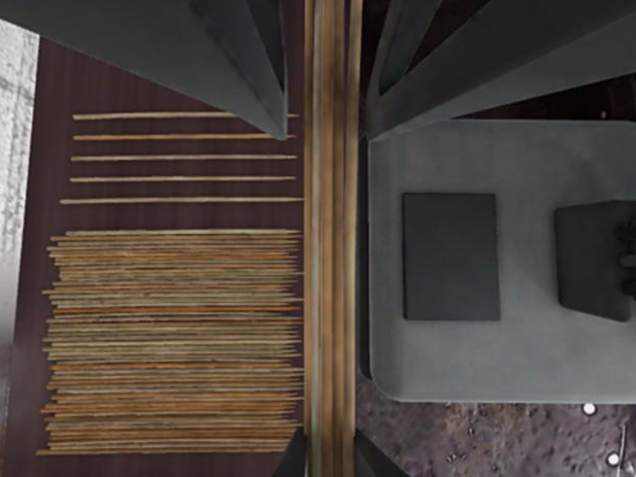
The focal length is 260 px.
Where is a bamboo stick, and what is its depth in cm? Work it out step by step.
Position in the image: (245, 375)
Endpoints: (52, 376), (299, 373)
Span in pixels = √((299 - 52)² + (376 - 373)²) = 247 px
Actual span ≈ 22.6 cm
Distance from the camera = focal length × actual span / span in pixels = 260 × 22.6 / 247 = 23.8 cm
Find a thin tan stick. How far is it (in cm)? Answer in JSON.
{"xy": [316, 103], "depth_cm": 8.9}
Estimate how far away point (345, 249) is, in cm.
8.5
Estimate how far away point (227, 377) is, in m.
0.24
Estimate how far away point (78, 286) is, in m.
0.25
